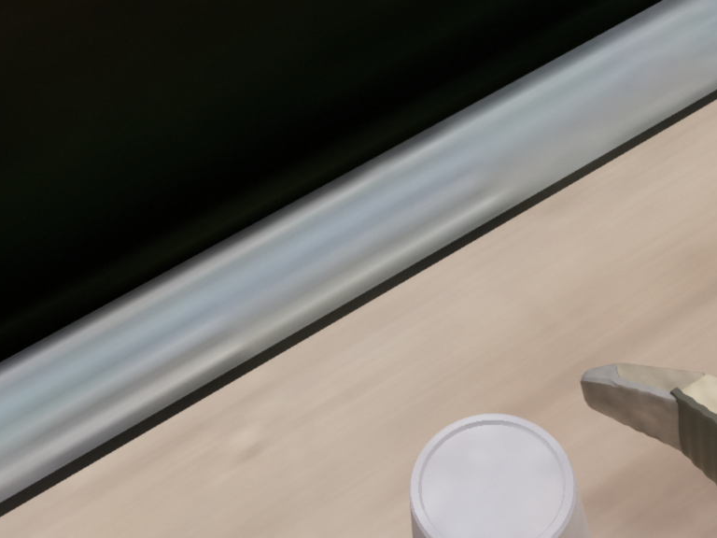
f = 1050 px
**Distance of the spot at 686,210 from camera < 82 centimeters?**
Yes.

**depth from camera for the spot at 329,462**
About 56.4 centimeters from the camera.

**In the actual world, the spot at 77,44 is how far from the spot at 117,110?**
Close to 5.7 centimeters.

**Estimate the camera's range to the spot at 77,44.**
The depth is 64.4 centimeters.

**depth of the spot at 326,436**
About 57.5 centimeters from the camera.

